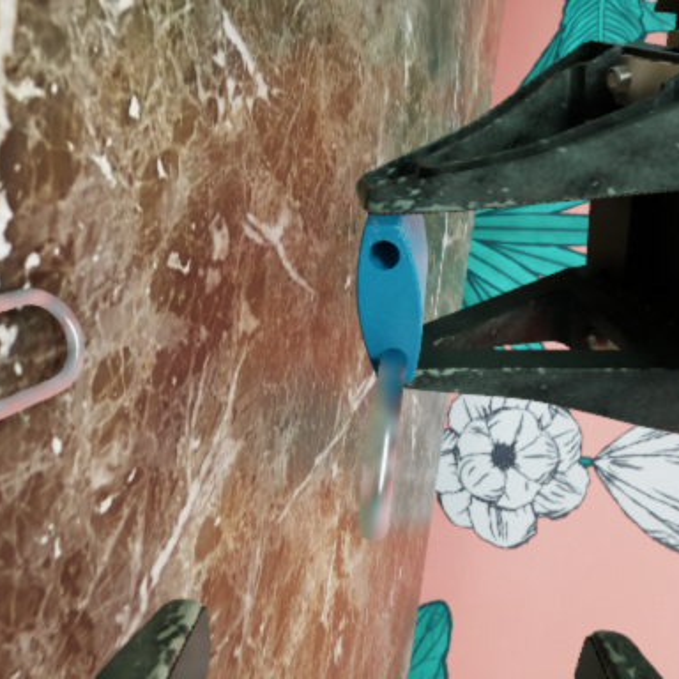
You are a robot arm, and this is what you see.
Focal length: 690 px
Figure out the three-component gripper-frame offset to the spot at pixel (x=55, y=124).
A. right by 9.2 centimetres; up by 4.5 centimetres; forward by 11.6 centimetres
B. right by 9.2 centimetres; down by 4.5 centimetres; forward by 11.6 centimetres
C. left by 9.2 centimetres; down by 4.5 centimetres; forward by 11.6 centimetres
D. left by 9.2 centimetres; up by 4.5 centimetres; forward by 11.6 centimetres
D. left by 9.2 centimetres; up by 4.5 centimetres; forward by 11.6 centimetres
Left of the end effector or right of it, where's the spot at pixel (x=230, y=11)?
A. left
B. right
A. left
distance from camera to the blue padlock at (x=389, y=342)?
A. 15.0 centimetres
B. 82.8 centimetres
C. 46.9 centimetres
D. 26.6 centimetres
A. 15.0 centimetres
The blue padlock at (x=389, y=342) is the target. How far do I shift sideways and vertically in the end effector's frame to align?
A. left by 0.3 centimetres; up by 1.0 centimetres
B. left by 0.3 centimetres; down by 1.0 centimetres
A. left by 0.3 centimetres; up by 1.0 centimetres
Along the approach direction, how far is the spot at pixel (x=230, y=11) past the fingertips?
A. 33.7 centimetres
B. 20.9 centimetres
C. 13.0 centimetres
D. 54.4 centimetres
B. 20.9 centimetres
